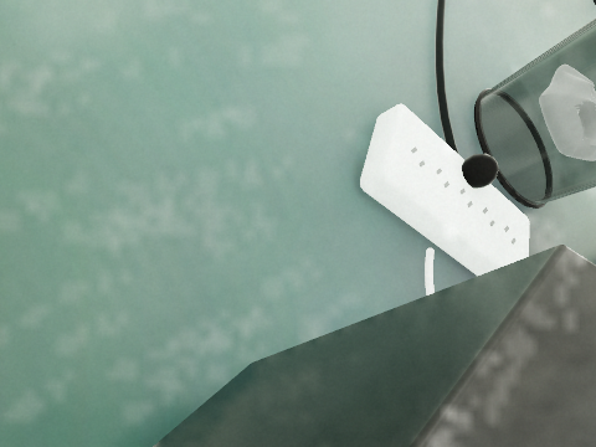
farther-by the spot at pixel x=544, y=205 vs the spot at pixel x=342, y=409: 24.7 inches.
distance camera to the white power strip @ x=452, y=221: 28.3 inches.
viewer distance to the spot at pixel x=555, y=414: 11.2 inches.
